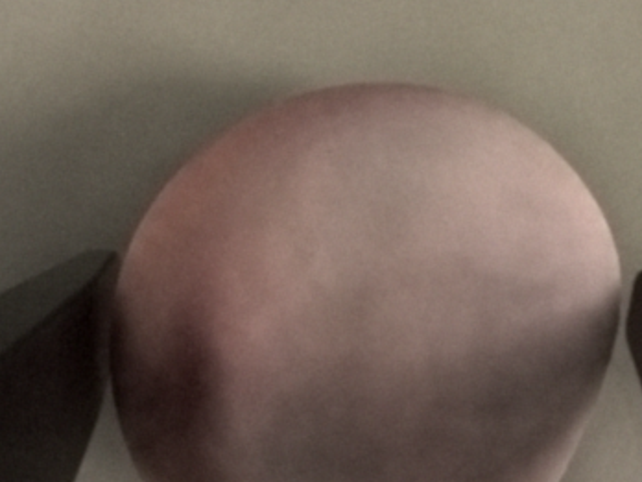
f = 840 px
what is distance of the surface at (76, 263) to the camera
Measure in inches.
4.0
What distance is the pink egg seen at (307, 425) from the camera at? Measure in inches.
3.3
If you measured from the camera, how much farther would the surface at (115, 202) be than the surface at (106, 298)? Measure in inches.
1.4
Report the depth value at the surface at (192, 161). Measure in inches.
3.9
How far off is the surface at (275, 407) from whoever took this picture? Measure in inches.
3.3
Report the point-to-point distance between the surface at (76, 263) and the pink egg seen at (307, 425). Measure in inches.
1.4
